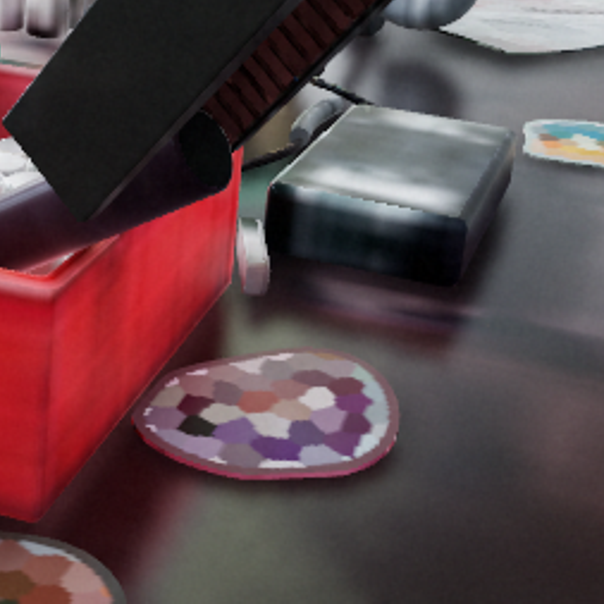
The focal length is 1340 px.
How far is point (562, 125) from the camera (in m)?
0.563
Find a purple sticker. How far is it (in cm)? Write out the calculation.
Location: (349, 407)
Edges: (131, 420), (398, 408)
Size in the image = √((398 - 131)² + (420 - 408)²) = 267 px
Physical size ≈ 6.4 cm
Depth = focal length × physical size / size in the image = 1340 × 6.4 / 267 = 32.1 cm
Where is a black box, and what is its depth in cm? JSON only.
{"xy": [407, 223], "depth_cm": 39.2}
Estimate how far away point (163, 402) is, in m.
0.316
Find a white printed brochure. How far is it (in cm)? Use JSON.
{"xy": [574, 27], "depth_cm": 73.8}
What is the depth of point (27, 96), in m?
0.226
